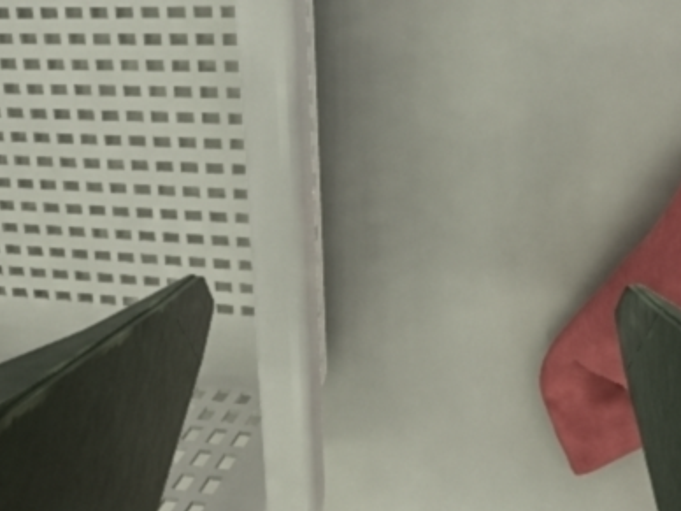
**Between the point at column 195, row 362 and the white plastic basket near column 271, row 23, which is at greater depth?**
The white plastic basket near column 271, row 23

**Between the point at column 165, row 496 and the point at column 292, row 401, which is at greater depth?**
The point at column 165, row 496

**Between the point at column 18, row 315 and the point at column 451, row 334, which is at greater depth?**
The point at column 18, row 315

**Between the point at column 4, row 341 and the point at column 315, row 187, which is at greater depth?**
The point at column 4, row 341

